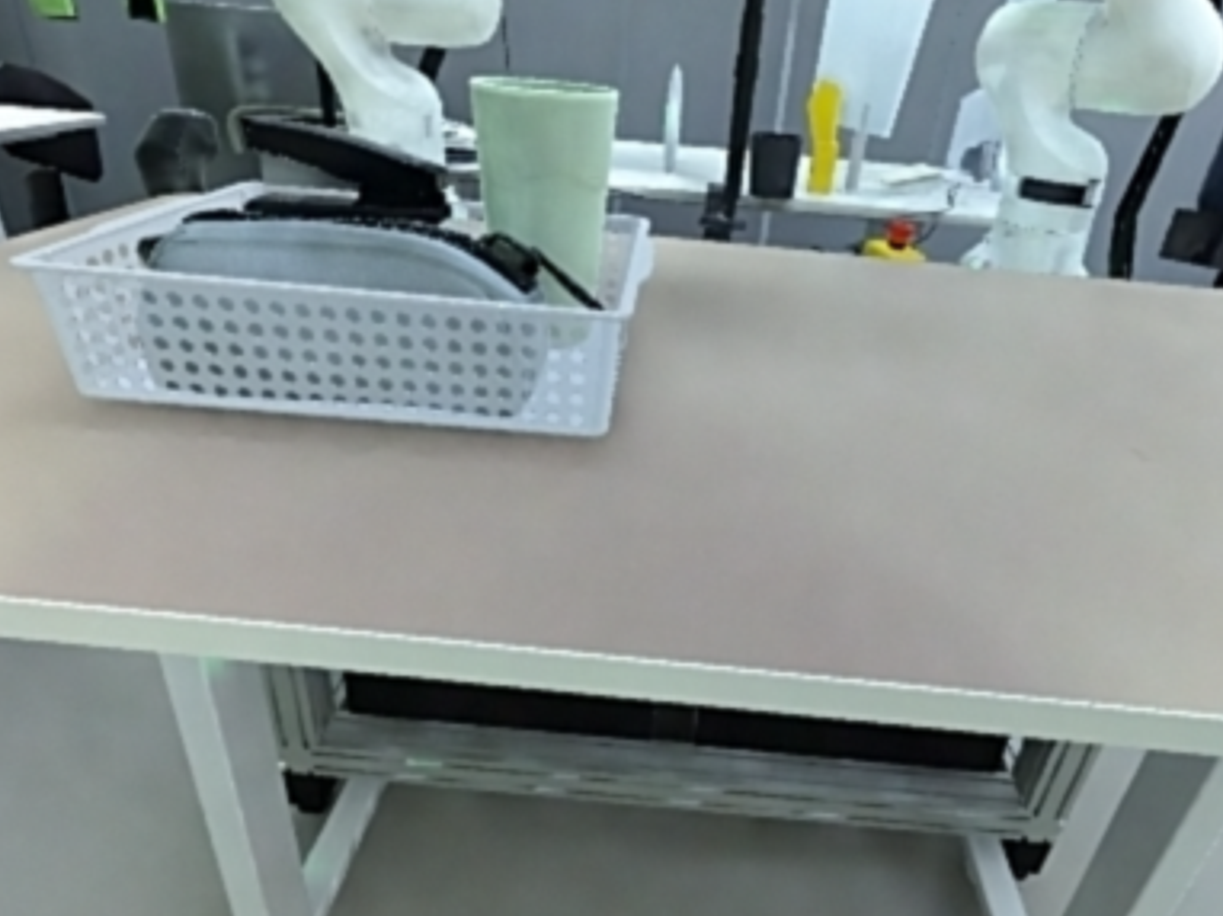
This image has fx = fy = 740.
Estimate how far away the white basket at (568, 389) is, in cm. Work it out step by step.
Real span ~ 27.8 cm
Opposite edges: (35, 279), (627, 326)
Apparent span = sqrt((627 - 35)**2 + (326 - 279)**2) = 594 px
Distance = focal length * real span / apparent span = 740 * 27.8 / 594 = 34.6 cm
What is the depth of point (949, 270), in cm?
77.2
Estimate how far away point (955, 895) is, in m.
1.073
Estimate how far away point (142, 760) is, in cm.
115.6
